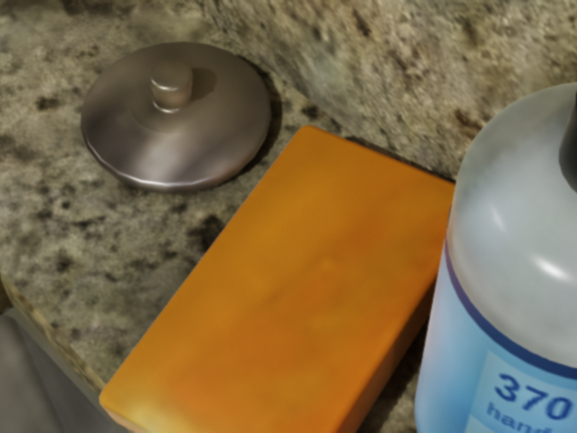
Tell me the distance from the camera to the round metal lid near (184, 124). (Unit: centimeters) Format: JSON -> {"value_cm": 37.3}
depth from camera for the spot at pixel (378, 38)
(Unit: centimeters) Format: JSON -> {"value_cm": 33.7}
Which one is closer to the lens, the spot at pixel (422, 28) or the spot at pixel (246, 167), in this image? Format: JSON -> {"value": "spot at pixel (422, 28)"}
